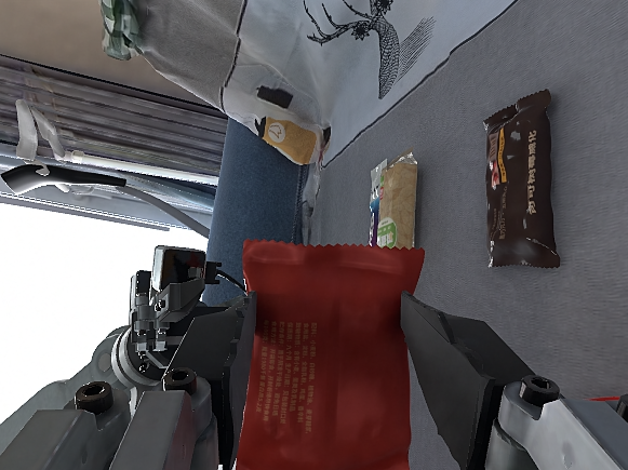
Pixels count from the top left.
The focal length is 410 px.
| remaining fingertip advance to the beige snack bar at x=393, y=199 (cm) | 29.2 |
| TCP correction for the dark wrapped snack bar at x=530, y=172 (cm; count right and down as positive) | [14.2, -2.6] |
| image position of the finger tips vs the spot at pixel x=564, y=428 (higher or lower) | higher |
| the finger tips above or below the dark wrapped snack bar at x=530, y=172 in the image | below |
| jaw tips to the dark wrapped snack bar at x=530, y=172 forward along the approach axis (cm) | 15.1 |
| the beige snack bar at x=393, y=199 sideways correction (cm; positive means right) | 8.9 |
